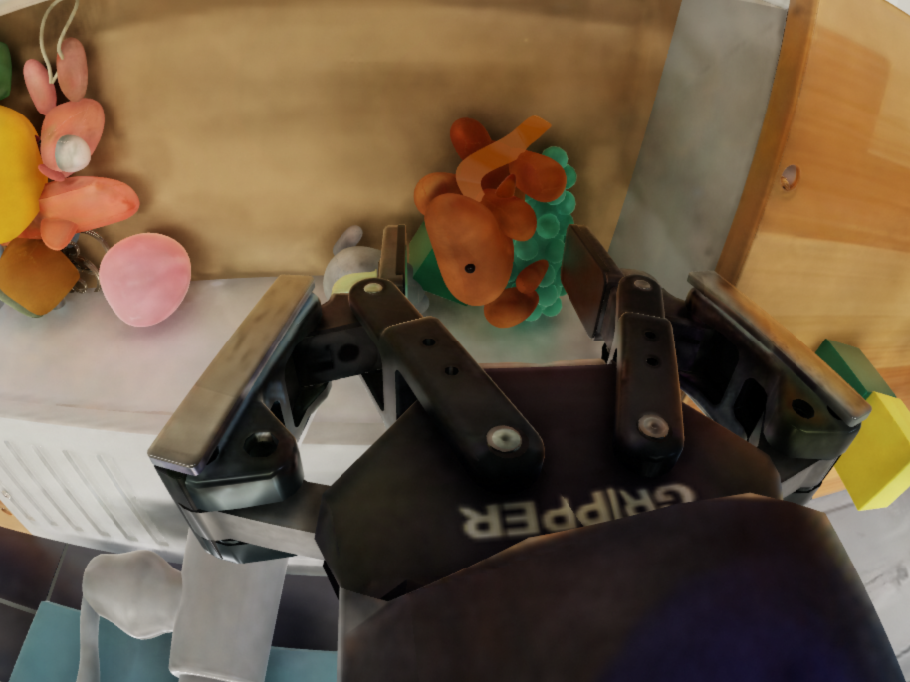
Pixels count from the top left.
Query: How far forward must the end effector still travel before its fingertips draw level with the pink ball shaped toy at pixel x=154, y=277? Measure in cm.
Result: About 1.9cm.
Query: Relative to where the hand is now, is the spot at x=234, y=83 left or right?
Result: Left.
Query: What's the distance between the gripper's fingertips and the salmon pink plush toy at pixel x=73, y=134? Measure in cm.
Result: About 16.3cm.
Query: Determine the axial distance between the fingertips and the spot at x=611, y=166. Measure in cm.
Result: About 4.8cm.
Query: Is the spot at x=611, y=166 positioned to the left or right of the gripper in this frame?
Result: Right.
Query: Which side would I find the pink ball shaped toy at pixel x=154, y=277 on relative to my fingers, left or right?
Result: Left.
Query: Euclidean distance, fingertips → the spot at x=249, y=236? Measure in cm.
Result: About 12.1cm.
